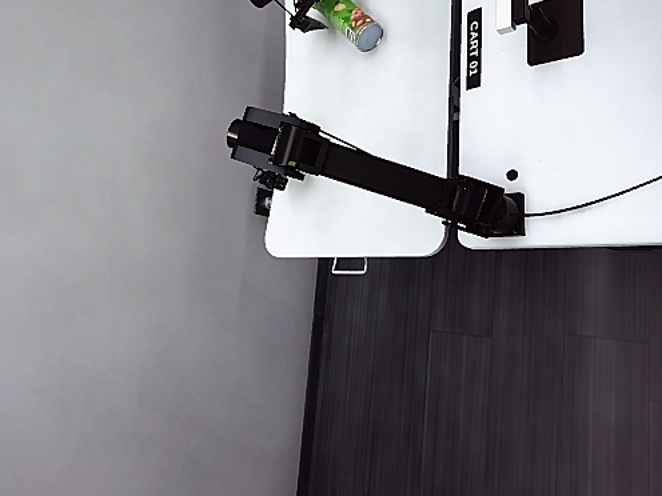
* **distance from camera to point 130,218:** 1.48 m
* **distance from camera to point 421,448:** 1.84 m
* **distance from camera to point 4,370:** 1.24 m
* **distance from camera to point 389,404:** 1.92 m
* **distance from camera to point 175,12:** 1.58 m
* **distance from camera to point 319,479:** 2.04 m
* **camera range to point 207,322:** 1.69 m
